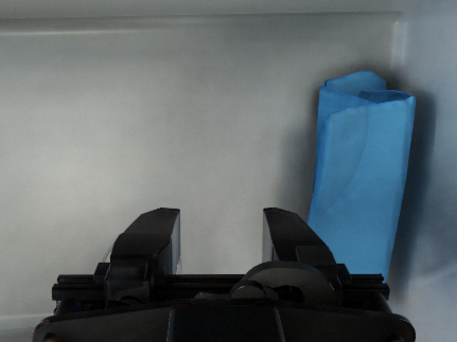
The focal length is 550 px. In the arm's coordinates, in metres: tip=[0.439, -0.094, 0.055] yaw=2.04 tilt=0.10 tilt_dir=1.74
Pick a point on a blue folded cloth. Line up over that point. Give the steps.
Blue folded cloth: at (378, 171)
Going straight down, the gripper lands at: (209, 193)
Error right in the picture: about 0.065 m
Error up in the picture: about 0.020 m
Picture right, in the arm's axes = (cos(yaw), sin(yaw)) = (cos(2.04), sin(2.04)) = (-0.452, 0.892)
Picture up, in the arm's axes = (-sin(yaw), cos(yaw)) = (-0.892, -0.452)
Move = error right * picture right + error up * picture up = 0.065 * (-0.452, 0.892) + 0.020 * (-0.892, -0.452) = (-0.047, 0.049) m
New position = tip + move = (0.439, -0.094) + (-0.047, 0.049) = (0.392, -0.045) m
Length of the move = sqrt((-0.047)^2 + 0.049^2) = 0.068 m
Lined up before moving (within 0.02 m)? 0.068 >= 0.02, so no
